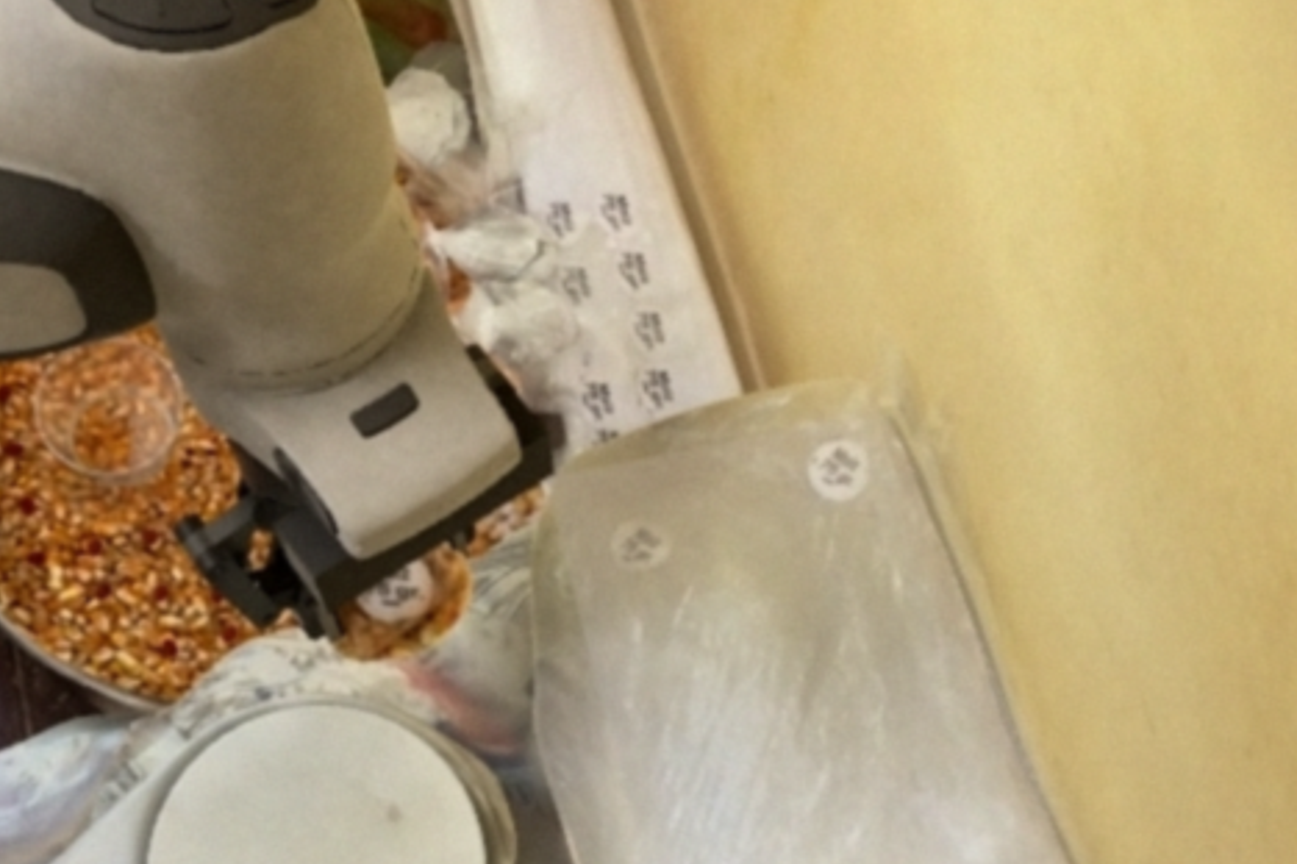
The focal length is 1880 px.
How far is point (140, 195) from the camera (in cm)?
50.2
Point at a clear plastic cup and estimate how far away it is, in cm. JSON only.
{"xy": [79, 387], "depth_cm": 102.5}
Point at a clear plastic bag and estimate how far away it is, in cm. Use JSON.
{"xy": [812, 793], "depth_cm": 79.7}
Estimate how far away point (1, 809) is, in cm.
93.3
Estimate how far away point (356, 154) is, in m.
0.516
